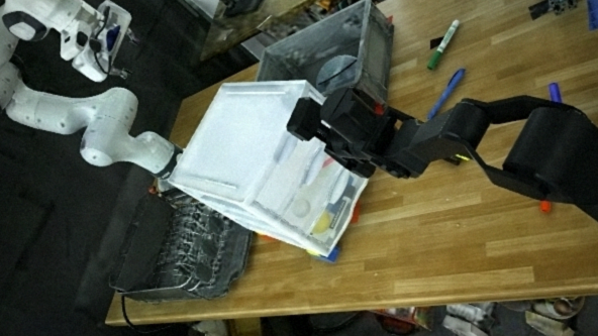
How much distance lies between the black dish rack at [214, 223] and the spot at pixel [323, 205], point to point? Answer in a sentence.
It's about 0.37 m.

Give the depth of the spot at pixel [323, 323] relative to the camera. Tell me briefly.
1.83 m, roughly.

depth from camera for the black dish rack at [214, 223]
Tell me briefly.
About 1.28 m from the camera.

Which is farther out, the spot at pixel [485, 12] or the spot at pixel [422, 332]? Answer in a sentence.
The spot at pixel [422, 332] is deeper.

